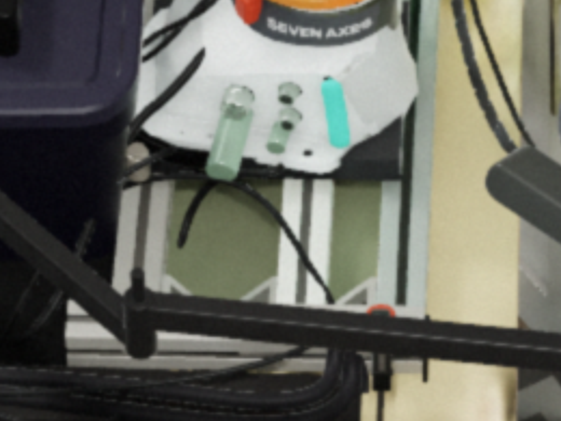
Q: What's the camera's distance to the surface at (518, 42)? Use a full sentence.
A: Along the camera's viewing axis, the surface at (518, 42) is 488 centimeters out.
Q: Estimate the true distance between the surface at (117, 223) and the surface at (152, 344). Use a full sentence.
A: The surface at (117, 223) and the surface at (152, 344) are 51 centimeters apart.
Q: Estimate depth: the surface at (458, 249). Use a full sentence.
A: Judging by eye, the surface at (458, 249) is 474 centimeters from the camera.
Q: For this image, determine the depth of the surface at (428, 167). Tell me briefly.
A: The surface at (428, 167) is at a depth of 475 centimeters.
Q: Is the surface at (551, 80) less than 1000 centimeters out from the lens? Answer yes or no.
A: yes
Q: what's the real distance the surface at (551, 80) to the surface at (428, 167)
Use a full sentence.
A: The direct distance between the surface at (551, 80) and the surface at (428, 167) works out to 39 centimeters.
